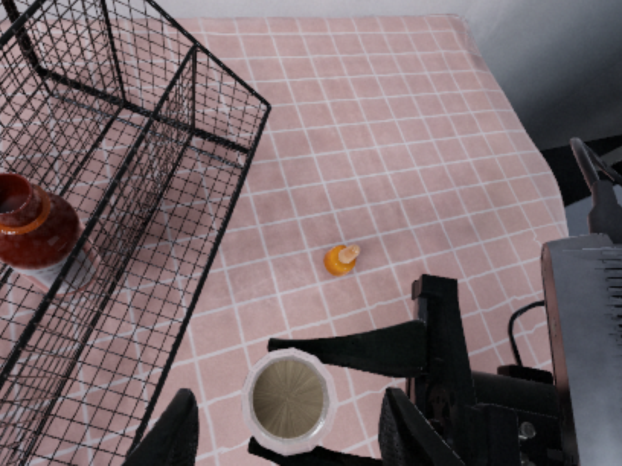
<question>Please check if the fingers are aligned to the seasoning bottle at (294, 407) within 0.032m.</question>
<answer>Yes.</answer>
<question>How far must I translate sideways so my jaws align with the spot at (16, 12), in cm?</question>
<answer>22.4cm to the left, approximately.</answer>
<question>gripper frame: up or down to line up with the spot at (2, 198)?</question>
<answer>You'd move up.</answer>
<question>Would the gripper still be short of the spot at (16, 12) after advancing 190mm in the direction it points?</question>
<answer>Yes.</answer>
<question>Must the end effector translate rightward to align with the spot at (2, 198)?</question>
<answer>No.</answer>
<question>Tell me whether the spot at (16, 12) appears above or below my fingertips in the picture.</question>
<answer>The spot at (16, 12) appears above the fingertips in the picture.</answer>
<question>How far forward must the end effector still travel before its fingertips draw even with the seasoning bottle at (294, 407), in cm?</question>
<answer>Estimated 1.9cm.</answer>
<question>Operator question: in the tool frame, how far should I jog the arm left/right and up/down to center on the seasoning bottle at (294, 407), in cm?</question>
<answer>You'd move 0.3cm to the right and 1.8cm down.</answer>
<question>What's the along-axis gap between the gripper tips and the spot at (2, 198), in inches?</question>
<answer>3.8in along the approach axis.</answer>
